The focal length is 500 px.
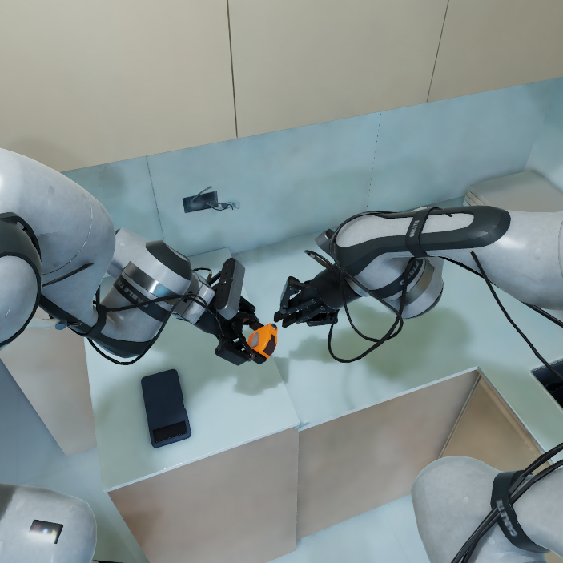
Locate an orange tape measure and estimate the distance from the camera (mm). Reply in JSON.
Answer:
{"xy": [260, 343], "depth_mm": 956}

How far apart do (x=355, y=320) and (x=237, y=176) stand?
18.48 inches

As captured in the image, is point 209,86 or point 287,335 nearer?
point 209,86

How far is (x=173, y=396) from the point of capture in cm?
106.2

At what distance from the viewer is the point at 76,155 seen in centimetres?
74.3

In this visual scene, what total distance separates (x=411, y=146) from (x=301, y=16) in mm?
757

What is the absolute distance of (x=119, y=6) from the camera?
630mm

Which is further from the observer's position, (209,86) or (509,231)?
(209,86)

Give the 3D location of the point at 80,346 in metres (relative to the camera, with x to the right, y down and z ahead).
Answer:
(-0.610, 0.197, 1.517)

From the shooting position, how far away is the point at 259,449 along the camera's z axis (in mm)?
1058

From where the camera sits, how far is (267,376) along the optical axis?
1.11 metres

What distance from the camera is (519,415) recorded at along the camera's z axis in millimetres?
1073

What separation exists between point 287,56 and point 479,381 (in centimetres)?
91.8

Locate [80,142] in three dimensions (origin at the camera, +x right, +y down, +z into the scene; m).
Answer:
(-0.296, -0.205, 0.731)

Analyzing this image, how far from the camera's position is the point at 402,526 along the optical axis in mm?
1714

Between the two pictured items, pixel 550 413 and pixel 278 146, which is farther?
pixel 278 146

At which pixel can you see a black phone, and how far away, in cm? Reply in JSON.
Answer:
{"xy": [158, 388], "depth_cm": 107.7}

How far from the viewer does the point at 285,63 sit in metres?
0.76

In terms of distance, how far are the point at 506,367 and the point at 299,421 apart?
50.6cm
